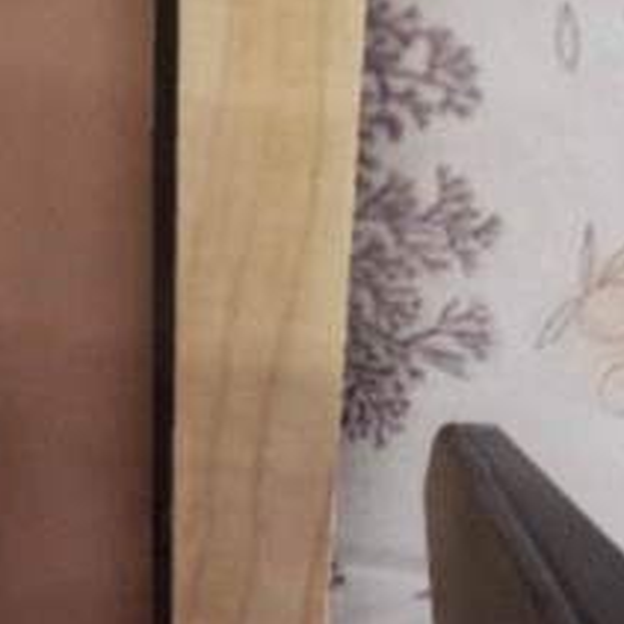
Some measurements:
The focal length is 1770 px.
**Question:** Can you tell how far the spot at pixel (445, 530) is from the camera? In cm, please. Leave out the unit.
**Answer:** 15

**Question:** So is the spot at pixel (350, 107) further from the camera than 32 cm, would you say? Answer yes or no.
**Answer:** no

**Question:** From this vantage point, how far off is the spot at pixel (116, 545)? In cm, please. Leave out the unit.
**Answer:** 17

